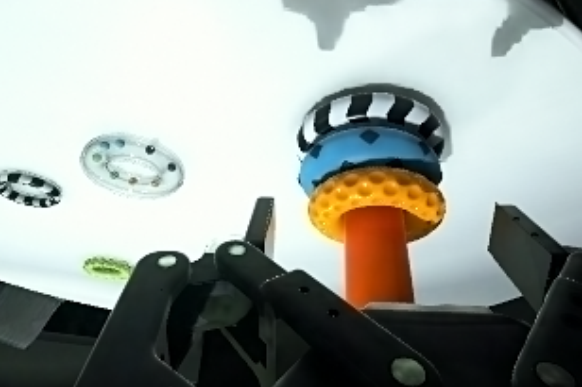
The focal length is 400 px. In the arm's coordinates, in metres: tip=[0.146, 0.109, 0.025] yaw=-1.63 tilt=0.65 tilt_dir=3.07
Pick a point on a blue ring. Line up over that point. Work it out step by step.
Blue ring: at (346, 144)
Where the gripper would land: (363, 44)
Offset right in the picture ~ -0.007 m
Offset up in the picture ~ -0.041 m
Picture right, in the arm's axes = (cos(yaw), sin(yaw)) = (cos(-1.63), sin(-1.63)) = (-0.059, -0.998)
Picture up, in the arm's axes = (-sin(yaw), cos(yaw)) = (0.998, -0.059)
Move = offset right * picture right + offset up * picture up = -0.007 * (-0.059, -0.998) + (-0.041) * (0.998, -0.059) = (-0.041, 0.009) m
Goal = tip + move = (0.146, 0.109) + (-0.041, 0.009) = (0.105, 0.118) m
Length of the move = sqrt((-0.041)**2 + 0.009**2) = 0.042 m
Lined up already (within 0.02 m)? 0.042 >= 0.02, so no
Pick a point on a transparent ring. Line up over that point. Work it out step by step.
Transparent ring: at (121, 148)
Where the gripper would land: (363, 44)
Offset right in the picture ~ -0.172 m
Offset up in the picture ~ -0.091 m
Picture right, in the arm's axes = (cos(yaw), sin(yaw)) = (cos(-1.63), sin(-1.63)) = (-0.059, -0.998)
Picture up, in the arm's axes = (-sin(yaw), cos(yaw)) = (0.998, -0.059)
Move = offset right * picture right + offset up * picture up = -0.172 * (-0.059, -0.998) + (-0.091) * (0.998, -0.059) = (-0.081, 0.177) m
Goal = tip + move = (0.146, 0.109) + (-0.081, 0.177) = (0.065, 0.286) m
Length of the move = sqrt((-0.081)**2 + 0.177**2) = 0.195 m
Lined up already (within 0.02 m)? 0.195 >= 0.02, so no
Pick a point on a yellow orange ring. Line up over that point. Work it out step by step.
Yellow orange ring: at (414, 191)
Where the gripper would land: (363, 44)
Offset right in the picture ~ 0.033 m
Offset up in the picture ~ -0.049 m
Picture right, in the arm's axes = (cos(yaw), sin(yaw)) = (cos(-1.63), sin(-1.63)) = (-0.059, -0.998)
Picture up, in the arm's axes = (-sin(yaw), cos(yaw)) = (0.998, -0.059)
Move = offset right * picture right + offset up * picture up = 0.033 * (-0.059, -0.998) + (-0.049) * (0.998, -0.059) = (-0.051, -0.030) m
Goal = tip + move = (0.146, 0.109) + (-0.051, -0.030) = (0.095, 0.079) m
Length of the move = sqrt((-0.051)**2 + (-0.030)**2) = 0.059 m
Lined up already (within 0.02 m)? 0.059 >= 0.02, so no
